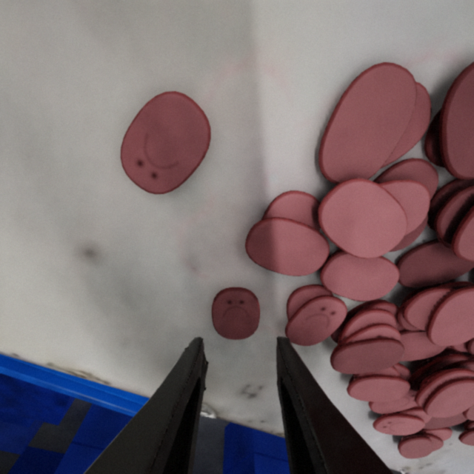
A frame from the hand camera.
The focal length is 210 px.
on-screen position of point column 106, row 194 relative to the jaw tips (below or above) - Above
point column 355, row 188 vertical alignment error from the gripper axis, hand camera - 7.0 cm up
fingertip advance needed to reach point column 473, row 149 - 0.8 cm
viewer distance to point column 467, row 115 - 6.1 cm
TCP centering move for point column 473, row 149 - 7.3 cm to the right, 8.2 cm up
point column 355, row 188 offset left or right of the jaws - 3.7 cm to the right
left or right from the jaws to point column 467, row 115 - Right
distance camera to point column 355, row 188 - 6.8 cm
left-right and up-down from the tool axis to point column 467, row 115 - 6.7 cm to the right, 9.1 cm up
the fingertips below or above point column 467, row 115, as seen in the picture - Below
